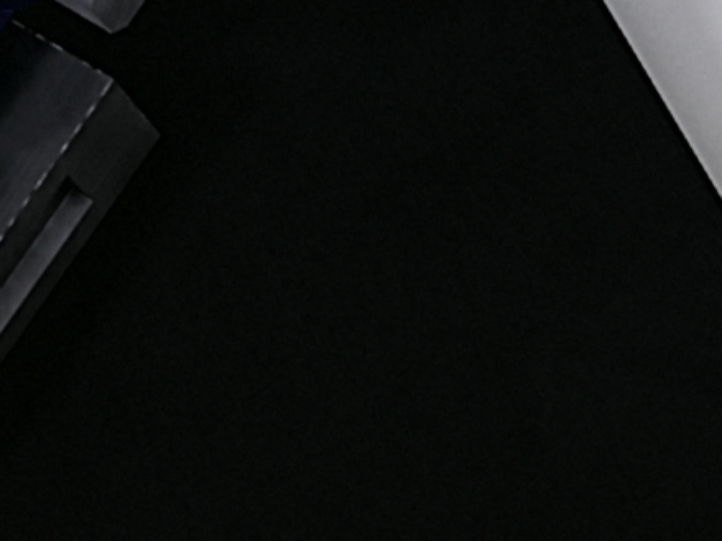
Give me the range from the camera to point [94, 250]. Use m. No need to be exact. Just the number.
0.63
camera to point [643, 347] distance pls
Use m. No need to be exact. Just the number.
0.59
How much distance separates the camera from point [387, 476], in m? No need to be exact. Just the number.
0.60
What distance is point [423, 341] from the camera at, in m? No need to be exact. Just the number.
0.60
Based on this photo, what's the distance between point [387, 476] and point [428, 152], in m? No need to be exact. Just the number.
0.07
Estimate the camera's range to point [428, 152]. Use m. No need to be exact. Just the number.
0.62
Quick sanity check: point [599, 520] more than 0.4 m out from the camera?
yes
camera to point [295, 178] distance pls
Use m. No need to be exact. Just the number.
0.62
